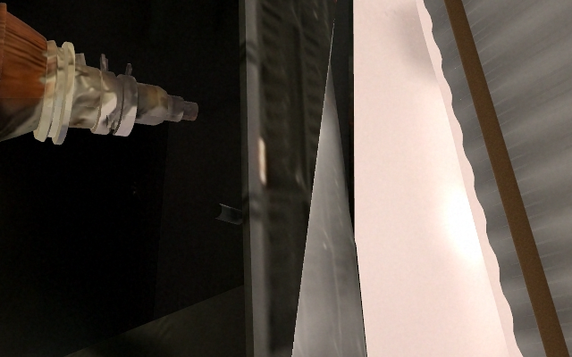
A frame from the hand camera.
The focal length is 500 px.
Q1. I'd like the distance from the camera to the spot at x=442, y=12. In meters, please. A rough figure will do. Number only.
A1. 1.9

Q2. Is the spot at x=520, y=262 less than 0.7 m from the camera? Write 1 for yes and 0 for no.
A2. 0

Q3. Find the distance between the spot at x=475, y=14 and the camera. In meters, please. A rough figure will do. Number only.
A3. 1.8

